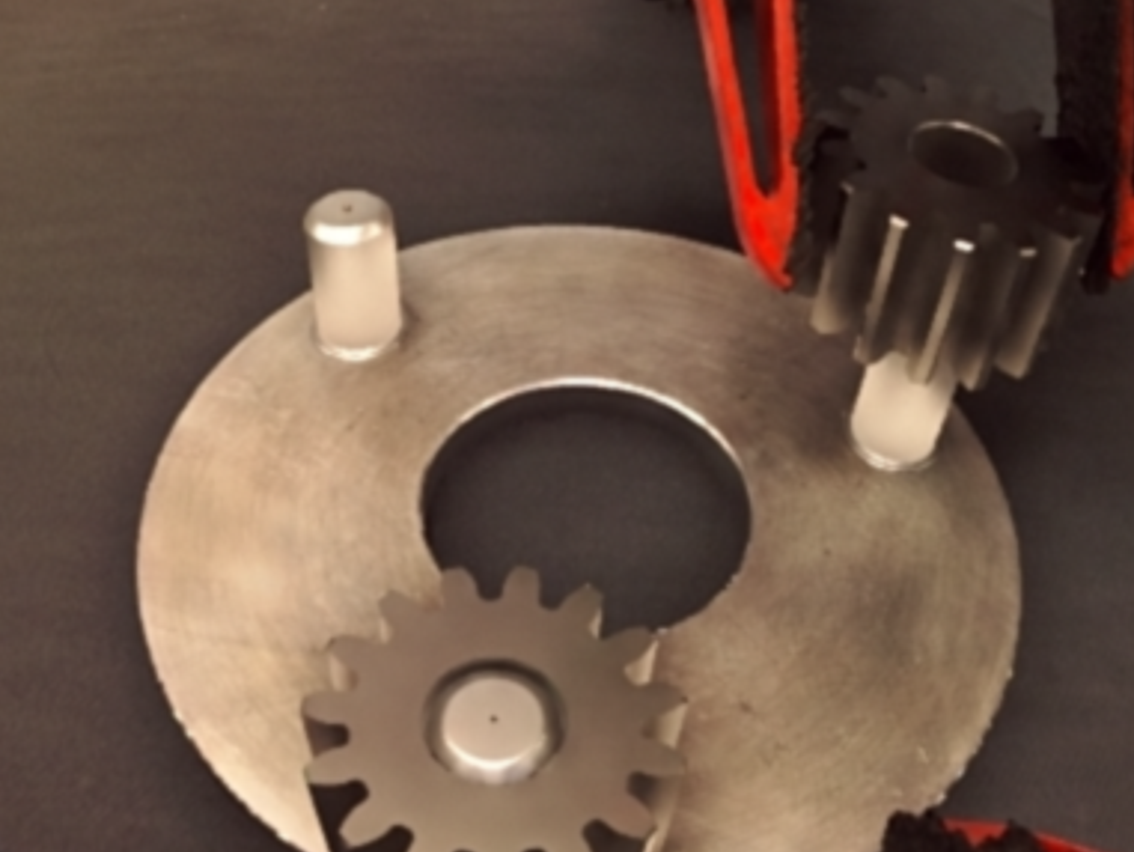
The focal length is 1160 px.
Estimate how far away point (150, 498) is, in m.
0.17
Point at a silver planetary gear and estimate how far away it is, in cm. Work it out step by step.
Location: (361, 731)
Edges: (304, 770), (686, 770)
Size in pixels = 686 - 304 = 382 px
Actual size ≈ 4.0 cm
Depth = focal length × actual size / size in pixels = 1160 × 4.0 / 382 = 12.1 cm
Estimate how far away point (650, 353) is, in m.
0.20
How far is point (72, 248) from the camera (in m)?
0.23
